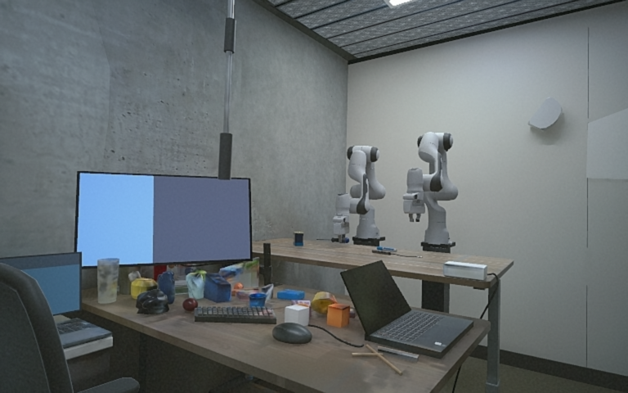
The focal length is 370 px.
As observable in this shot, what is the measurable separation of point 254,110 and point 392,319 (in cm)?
172.0

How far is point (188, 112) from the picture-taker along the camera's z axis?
2050 mm

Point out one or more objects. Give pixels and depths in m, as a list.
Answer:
- black laptop [433, 336]: 1.074 m
- white power box [450, 266]: 1.374 m
- orange block [334, 316]: 1.205 m
- tumbler [112, 269]: 1.385 m
- dark blue box [217, 294]: 1.441 m
- computer mouse [296, 335]: 1.041 m

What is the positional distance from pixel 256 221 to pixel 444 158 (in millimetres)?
1290

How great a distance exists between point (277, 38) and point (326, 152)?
991mm

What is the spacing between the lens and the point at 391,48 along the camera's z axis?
3209 mm

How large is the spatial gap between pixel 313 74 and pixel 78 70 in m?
1.81

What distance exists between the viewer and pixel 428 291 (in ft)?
7.82

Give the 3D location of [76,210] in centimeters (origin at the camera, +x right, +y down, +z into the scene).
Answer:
(-90.8, 5.2, 142.8)

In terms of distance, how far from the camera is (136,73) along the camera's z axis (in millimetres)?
1808

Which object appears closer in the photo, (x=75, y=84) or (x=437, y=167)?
(x=75, y=84)

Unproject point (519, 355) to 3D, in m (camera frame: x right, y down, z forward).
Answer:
(1.454, 1.125, 2.642)

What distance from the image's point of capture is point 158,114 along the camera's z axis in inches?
74.84

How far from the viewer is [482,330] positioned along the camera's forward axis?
3.934 feet

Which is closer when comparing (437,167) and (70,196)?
(70,196)

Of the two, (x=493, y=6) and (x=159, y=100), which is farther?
(x=493, y=6)

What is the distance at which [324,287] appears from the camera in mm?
3159

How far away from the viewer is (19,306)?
0.44 meters
